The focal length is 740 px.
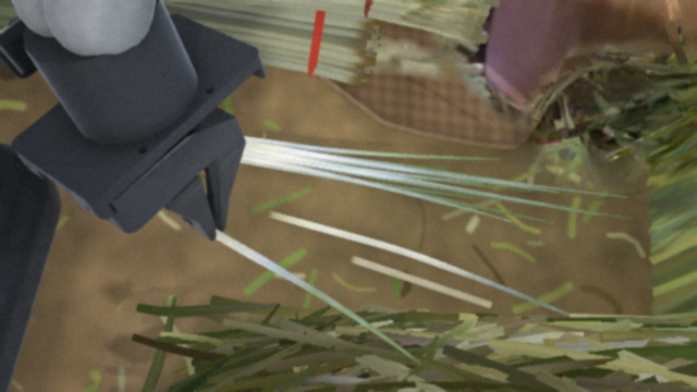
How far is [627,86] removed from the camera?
52.9cm

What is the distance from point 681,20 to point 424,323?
315mm

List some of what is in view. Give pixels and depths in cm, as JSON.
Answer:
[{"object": "long whitish stalk", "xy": [291, 277], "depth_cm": 36.2}, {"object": "long white stalk", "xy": [377, 267], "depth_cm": 49.5}]

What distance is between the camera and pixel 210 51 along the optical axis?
0.339m

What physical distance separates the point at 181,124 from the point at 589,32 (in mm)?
353

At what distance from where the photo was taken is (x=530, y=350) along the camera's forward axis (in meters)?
0.328

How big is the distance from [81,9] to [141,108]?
4.9cm

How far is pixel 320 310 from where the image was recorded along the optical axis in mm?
456

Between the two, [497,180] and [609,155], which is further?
[609,155]

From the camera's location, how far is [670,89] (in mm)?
514

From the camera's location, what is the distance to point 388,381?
0.333 metres

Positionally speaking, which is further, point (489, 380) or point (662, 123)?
point (662, 123)

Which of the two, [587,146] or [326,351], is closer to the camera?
[326,351]

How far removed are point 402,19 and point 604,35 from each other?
0.634 ft

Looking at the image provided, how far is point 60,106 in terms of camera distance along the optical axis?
0.335m

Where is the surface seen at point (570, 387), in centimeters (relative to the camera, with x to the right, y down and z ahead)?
(8.7, 7.5, 28.8)

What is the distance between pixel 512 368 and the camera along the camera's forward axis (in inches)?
12.33

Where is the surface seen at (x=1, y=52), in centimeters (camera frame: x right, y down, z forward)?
(-16.4, -6.8, 34.8)
